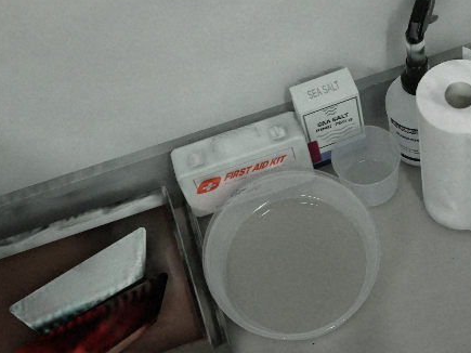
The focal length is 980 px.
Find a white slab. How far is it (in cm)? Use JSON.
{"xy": [108, 275], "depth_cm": 140.8}
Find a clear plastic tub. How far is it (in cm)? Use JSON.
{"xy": [269, 240], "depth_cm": 147.1}
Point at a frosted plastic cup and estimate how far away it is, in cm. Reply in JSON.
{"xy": [375, 172], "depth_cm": 153.2}
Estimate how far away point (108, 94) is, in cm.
138.0
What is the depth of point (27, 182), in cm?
149.8
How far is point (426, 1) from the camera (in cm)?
131.1
